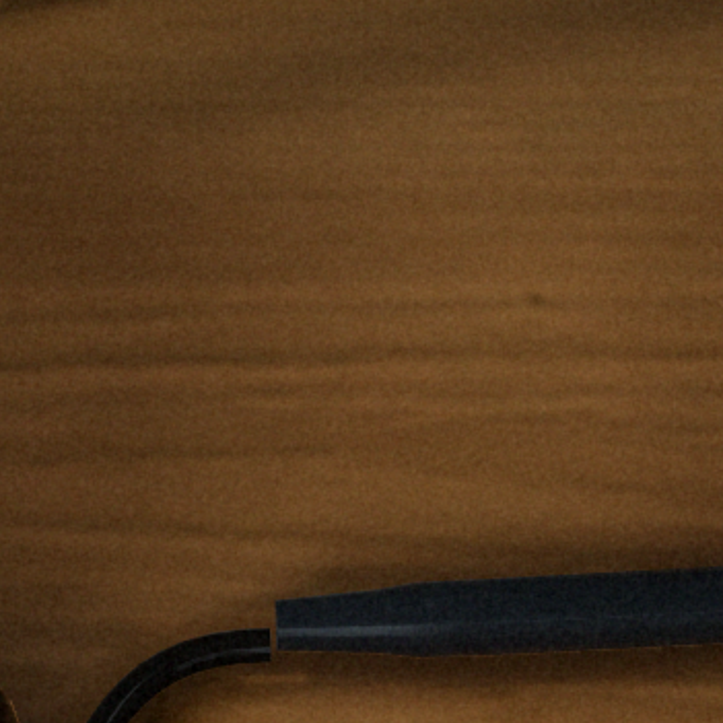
Question: Give me the range from the camera to the spot at (445, 583). Give it in inches.
Answer: Maybe 20 inches.

Question: the spot at (520, 590) further than 43 inches from cam
Yes or no?
Answer: no

Question: What distance separates the spot at (171, 658) from the camera? Give it in inches.
Answer: I'd say 20 inches.

Question: Please report the distance between the lens and the spot at (345, 629). Give it in inches.
Answer: The spot at (345, 629) sits about 20 inches away.

Question: Are the camera and the spot at (118, 691) separated by more than 28 inches? Yes or no?
Answer: no

